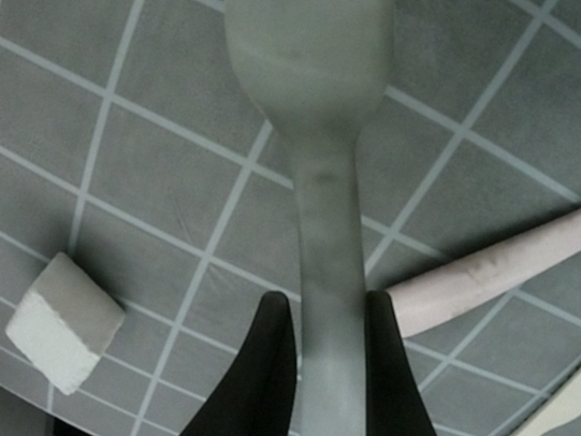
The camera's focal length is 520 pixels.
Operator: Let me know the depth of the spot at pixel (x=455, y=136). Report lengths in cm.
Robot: 13.5 cm.
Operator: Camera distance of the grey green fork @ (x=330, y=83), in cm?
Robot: 7.5 cm.
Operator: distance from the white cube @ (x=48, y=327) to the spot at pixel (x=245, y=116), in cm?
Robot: 10.0 cm.
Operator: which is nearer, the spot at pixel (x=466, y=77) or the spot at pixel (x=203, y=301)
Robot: The spot at pixel (x=466, y=77).
